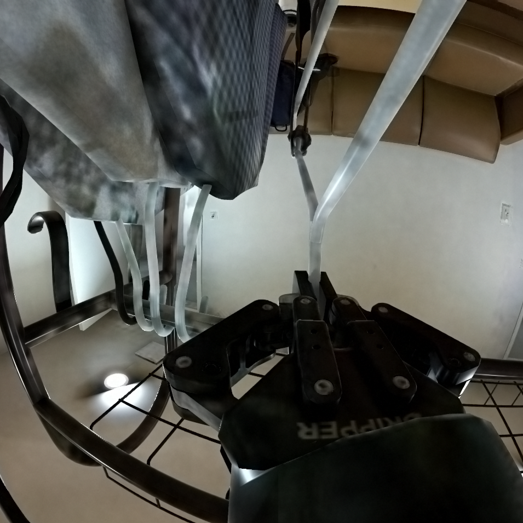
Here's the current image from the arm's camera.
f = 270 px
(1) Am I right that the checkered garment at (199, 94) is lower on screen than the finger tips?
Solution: No.
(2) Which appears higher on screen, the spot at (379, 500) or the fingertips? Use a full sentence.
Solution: In the photo, the fingertips appear higher than the spot at (379, 500).
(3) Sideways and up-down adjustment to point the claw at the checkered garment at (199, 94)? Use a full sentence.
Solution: The planar move that aligns the end effector with the checkered garment at (199, 94) is 6.5 centimetres to the left and 11.9 centimetres up.
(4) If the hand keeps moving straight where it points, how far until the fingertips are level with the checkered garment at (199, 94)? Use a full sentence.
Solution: For the fingertips to be even with the checkered garment at (199, 94), the arm must advance 0.7 centimetres.
